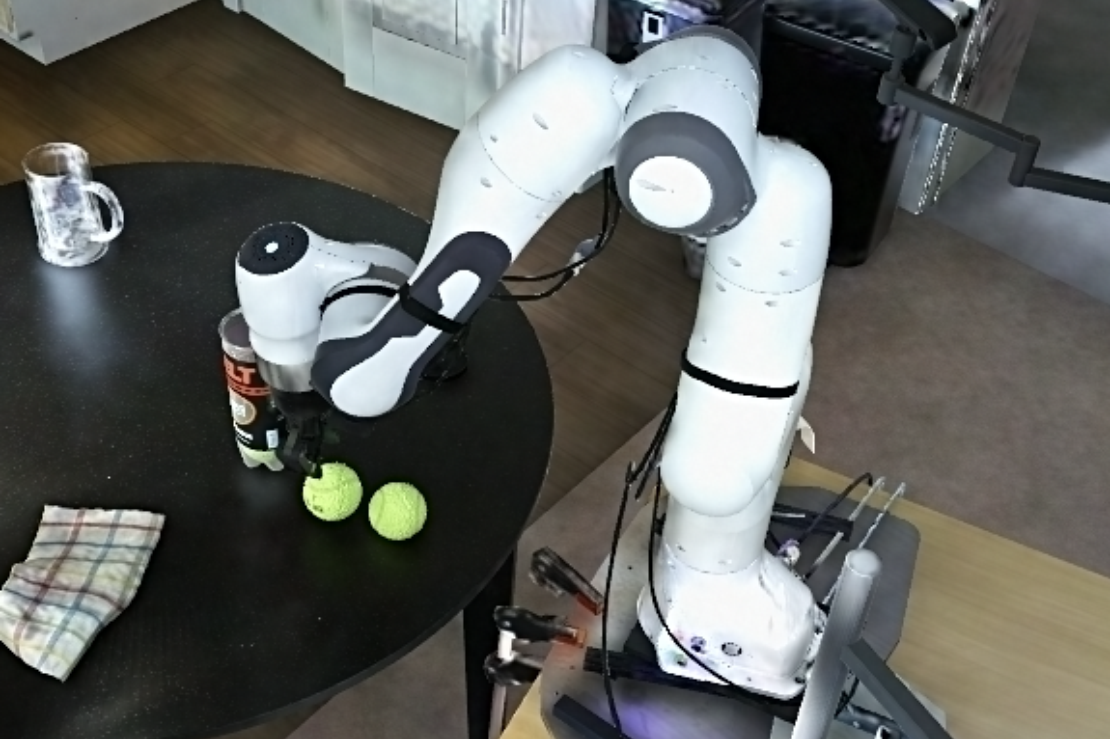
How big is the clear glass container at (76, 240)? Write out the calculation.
True size ≈ 16.8 cm
Edges: (64, 142), (87, 264)
Size in pixels = √((87 − 64)² + (264 − 142)²) = 124 px
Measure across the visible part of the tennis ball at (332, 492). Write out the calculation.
True size ≈ 6.6 cm
Edges: (311, 509), (356, 474)
Size in pixels = √((356 − 311)² + (509 − 474)²) = 57 px
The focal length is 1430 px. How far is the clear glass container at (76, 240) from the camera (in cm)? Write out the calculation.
Distance = focal length × true size ÷ size in pixels = 1430 × 16.8 ÷ 124 = 193.7 cm
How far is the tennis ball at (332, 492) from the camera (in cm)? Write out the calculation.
Distance = focal length × true size ÷ size in pixels = 1430 × 6.6 ÷ 57 = 165.6 cm
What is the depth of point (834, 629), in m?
1.203
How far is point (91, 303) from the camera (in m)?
1.962
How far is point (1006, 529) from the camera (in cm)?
287.2
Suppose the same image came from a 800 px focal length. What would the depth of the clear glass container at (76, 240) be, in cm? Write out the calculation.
Distance = focal length × true size ÷ size in pixels = 800 × 16.8 ÷ 124 = 108.4 cm
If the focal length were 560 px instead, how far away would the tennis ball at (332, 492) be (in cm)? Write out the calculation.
Distance = focal length × true size ÷ size in pixels = 560 × 6.6 ÷ 57 = 64.8 cm
